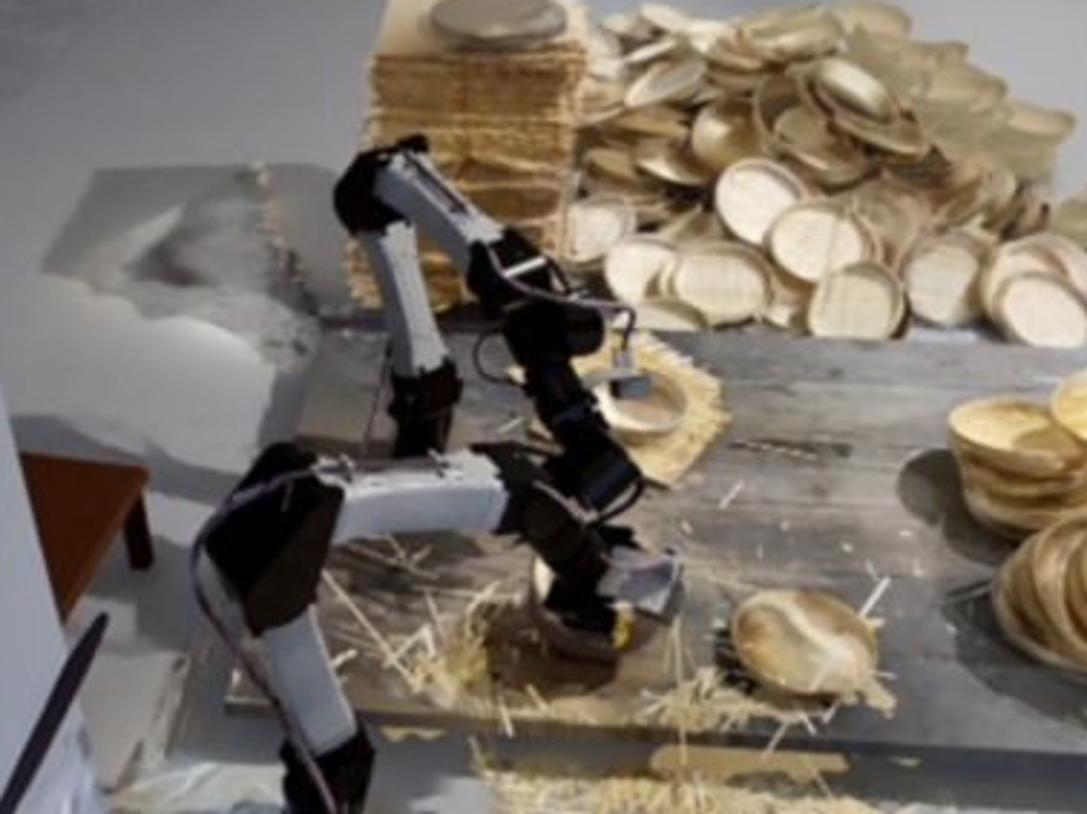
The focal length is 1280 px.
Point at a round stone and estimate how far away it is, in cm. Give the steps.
Position in the image: (510, 7)
Endpoints: (432, 18), (565, 18)
Apparent span = 565 - 432 = 133 px
True span ≈ 20.1 cm
Depth = focal length * true span / apparent span = 1280 * 20.1 / 133 = 193.4 cm
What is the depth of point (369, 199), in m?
1.553
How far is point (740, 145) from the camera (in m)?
2.412
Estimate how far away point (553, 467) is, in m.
1.193
